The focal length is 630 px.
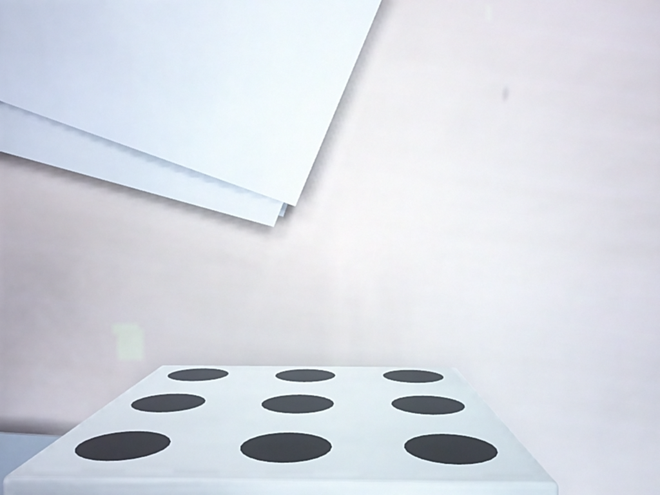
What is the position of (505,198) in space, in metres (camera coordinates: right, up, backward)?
(0.047, 0.013, -0.168)

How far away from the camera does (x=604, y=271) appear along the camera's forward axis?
168mm

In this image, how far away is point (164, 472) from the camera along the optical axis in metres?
0.065

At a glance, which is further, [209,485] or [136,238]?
[136,238]

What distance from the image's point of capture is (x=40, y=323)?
169mm

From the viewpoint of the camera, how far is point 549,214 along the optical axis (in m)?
0.168

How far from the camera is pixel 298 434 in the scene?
0.077 metres

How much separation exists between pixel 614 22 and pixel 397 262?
8.6 centimetres

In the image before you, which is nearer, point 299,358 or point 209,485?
point 209,485

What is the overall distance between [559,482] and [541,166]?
0.085 metres

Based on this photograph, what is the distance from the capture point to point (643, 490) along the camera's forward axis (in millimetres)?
170

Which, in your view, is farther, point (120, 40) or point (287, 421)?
point (120, 40)

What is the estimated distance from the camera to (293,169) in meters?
0.162

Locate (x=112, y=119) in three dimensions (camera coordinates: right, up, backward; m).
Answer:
(-0.056, 0.033, -0.162)

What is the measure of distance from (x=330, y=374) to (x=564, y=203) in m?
0.091

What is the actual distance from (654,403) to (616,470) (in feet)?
0.069

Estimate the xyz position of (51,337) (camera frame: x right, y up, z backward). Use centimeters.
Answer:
(-7.5, -2.4, -16.9)

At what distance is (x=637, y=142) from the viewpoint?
167 mm

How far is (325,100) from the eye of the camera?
0.163 meters

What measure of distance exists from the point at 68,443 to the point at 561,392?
0.441 feet

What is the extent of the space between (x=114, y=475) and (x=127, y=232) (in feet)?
0.370
